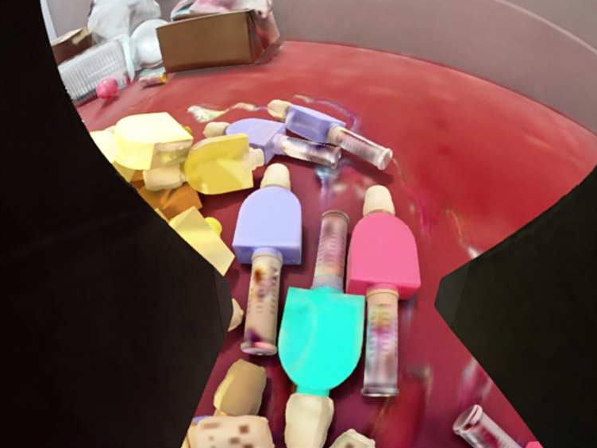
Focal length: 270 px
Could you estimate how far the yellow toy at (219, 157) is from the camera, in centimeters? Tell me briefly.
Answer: Measured from the camera, the yellow toy at (219, 157) is 23.1 cm away.
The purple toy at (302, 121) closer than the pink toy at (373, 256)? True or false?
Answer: false
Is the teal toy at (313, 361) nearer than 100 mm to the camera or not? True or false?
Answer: false
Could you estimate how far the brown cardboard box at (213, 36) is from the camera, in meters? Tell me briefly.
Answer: The brown cardboard box at (213, 36) has a depth from the camera of 0.482 m.
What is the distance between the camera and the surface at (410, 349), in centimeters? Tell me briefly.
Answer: From where the picture was taken, the surface at (410, 349) is about 16.5 cm away.
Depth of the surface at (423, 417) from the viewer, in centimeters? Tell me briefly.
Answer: Looking through the camera, the surface at (423, 417) is about 13.3 cm away.
